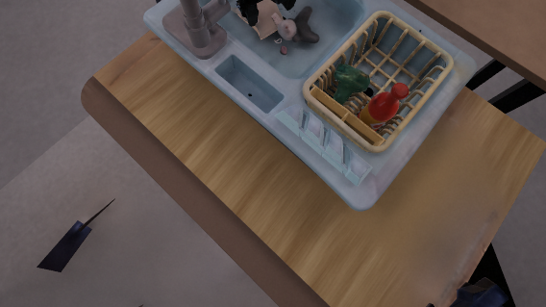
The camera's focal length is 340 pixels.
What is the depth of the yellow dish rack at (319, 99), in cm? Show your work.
Actual size ≈ 12.9 cm
Opposite edges: (339, 47), (417, 111)
Apparent size = √((417 − 339)² + (111 − 47)²) = 101 px
Distance from the camera = focal length × actual size / apparent size = 340 × 12.9 / 101 = 43.4 cm
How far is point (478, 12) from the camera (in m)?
0.646
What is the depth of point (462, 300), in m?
0.395
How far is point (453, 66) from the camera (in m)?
0.469
